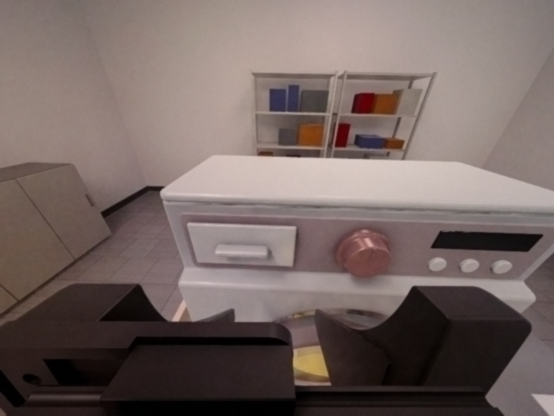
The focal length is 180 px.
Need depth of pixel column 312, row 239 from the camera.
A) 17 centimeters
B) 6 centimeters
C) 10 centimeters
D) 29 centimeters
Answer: A
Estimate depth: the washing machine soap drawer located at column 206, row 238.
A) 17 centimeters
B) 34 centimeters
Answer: A
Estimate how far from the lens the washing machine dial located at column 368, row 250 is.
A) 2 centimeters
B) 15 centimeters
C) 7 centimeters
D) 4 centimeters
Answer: B
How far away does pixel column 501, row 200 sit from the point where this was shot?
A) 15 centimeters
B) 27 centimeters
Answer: A
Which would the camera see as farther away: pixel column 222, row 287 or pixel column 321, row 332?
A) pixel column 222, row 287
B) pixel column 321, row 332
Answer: A
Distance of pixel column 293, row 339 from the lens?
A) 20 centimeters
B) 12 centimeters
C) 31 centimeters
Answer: A
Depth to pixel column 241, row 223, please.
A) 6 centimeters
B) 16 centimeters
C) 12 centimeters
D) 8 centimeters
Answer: B
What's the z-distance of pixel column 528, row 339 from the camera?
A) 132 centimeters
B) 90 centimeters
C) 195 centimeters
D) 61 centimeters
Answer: D
